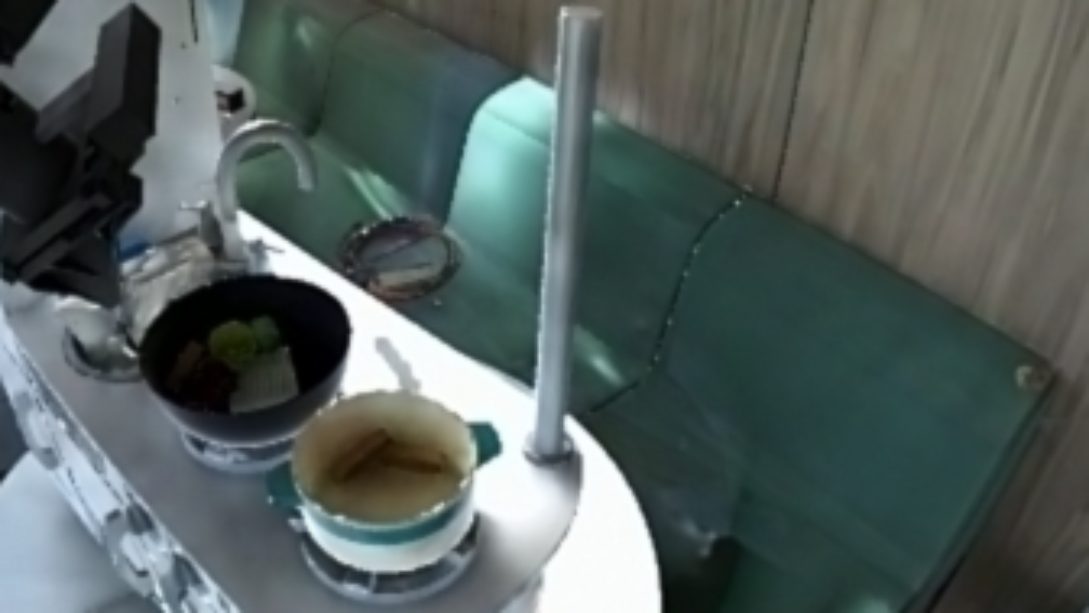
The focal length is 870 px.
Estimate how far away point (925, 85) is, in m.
1.437
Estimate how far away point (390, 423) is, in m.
0.620
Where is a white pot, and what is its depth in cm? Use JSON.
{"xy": [384, 510], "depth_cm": 58.5}
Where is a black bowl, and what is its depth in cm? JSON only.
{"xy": [319, 312], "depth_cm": 70.2}
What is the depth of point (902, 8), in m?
1.416
